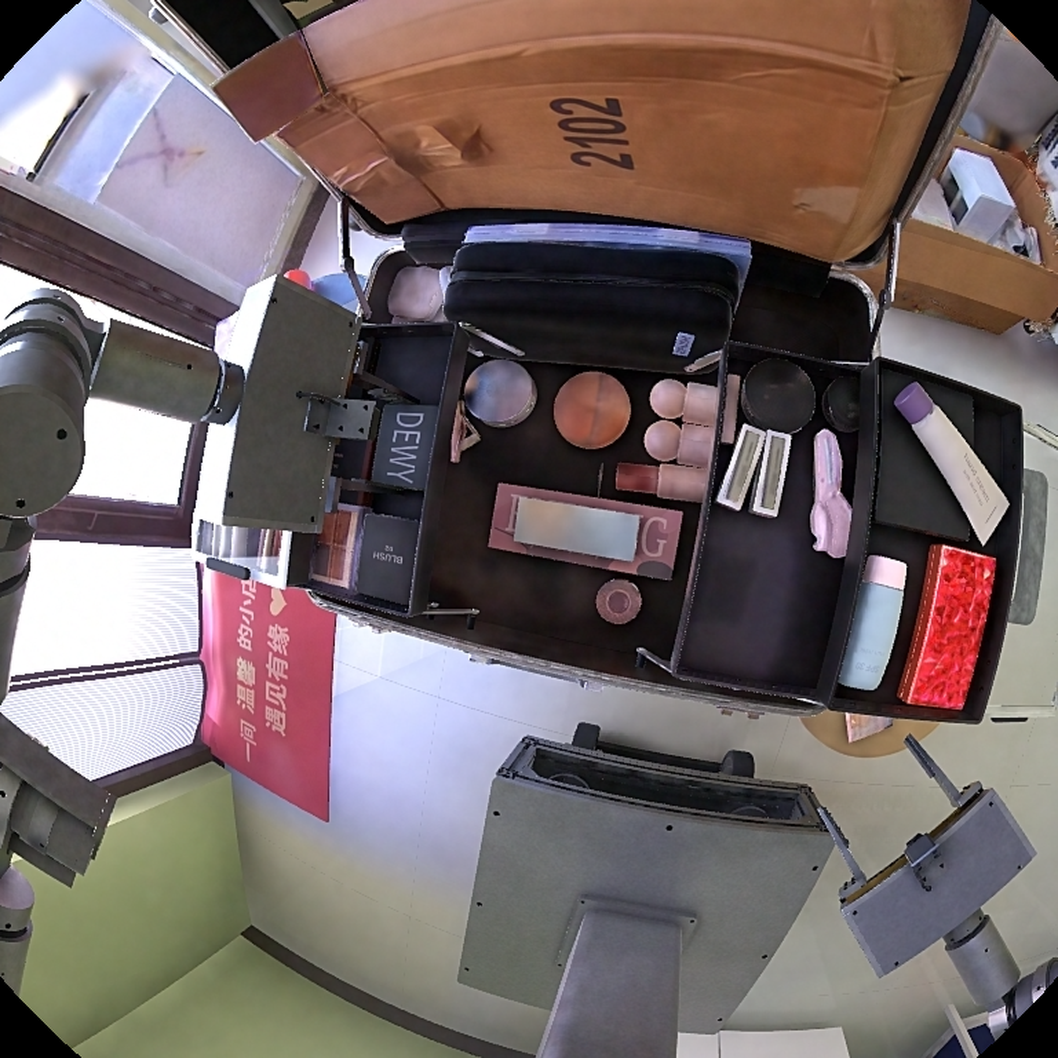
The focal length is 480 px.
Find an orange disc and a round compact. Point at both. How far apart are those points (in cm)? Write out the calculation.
Orange disc: at (586, 416), depth ≈ 46.3 cm
Round compact: at (499, 383), depth ≈ 48.0 cm
Offset across the image ≈ 9.6 cm
Depth offset = 48.0 − 46.3 = 1.7 cm
Straight-line distance = √(offset across the image² + depth offset²) = √(9.6² + 1.7²) = 9.7 cm
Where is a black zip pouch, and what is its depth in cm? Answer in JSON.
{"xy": [683, 309], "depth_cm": 33.2}
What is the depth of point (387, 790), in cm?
111.8
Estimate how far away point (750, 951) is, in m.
0.487
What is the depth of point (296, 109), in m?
0.228
